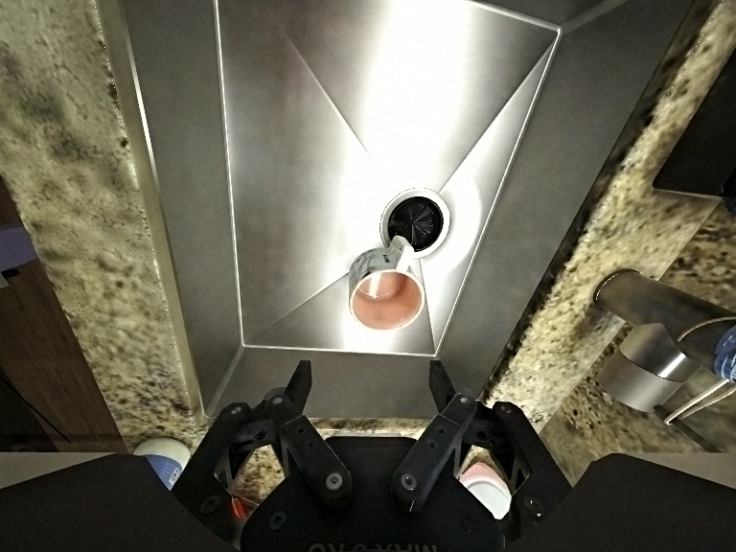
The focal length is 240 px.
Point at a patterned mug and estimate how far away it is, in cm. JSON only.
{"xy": [389, 308], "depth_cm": 39.7}
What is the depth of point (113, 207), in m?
0.18
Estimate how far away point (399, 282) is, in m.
0.41
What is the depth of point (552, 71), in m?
0.29
